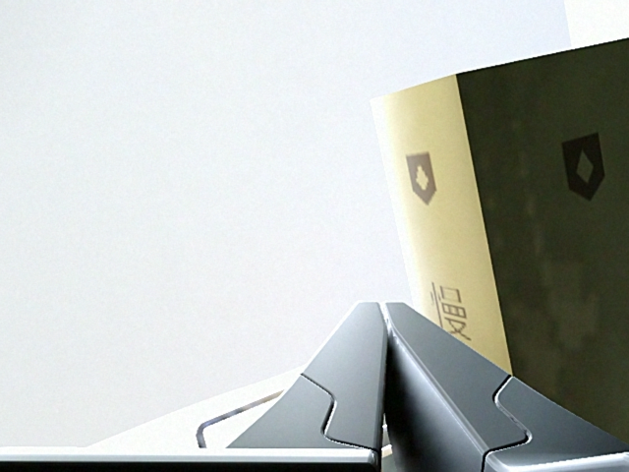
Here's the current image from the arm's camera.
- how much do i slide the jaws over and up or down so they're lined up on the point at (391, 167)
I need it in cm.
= 0.5 to the right; 2.2 up
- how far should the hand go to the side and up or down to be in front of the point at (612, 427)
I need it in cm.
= 5.1 to the right; 2.7 down
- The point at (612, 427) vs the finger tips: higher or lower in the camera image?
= lower
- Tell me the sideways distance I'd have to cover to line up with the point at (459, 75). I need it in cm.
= 1.4 to the right
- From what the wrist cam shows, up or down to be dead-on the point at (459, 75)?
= up
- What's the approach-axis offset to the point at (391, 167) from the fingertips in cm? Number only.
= 3.1
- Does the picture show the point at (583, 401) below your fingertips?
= yes
